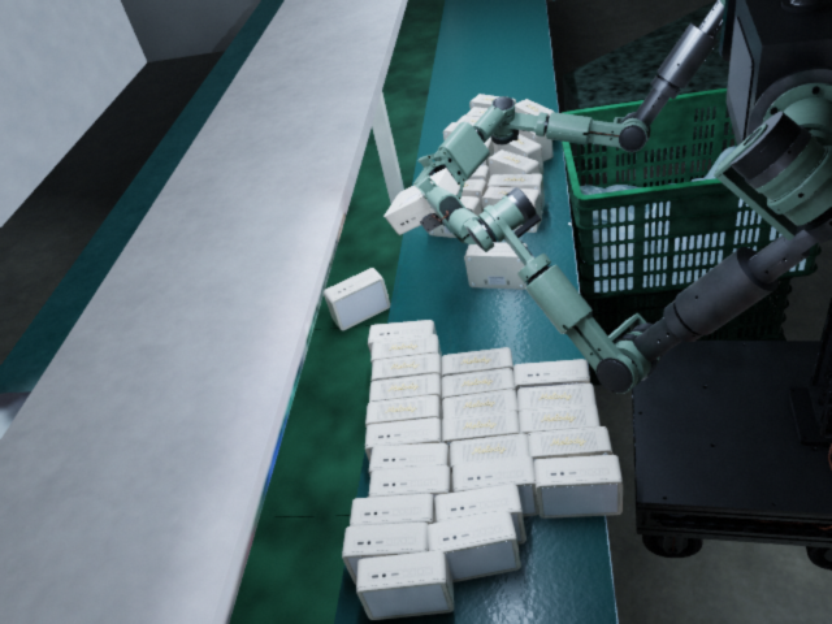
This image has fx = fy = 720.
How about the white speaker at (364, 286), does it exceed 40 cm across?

no

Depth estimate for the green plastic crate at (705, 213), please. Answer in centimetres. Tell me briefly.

Depth: 184 cm.

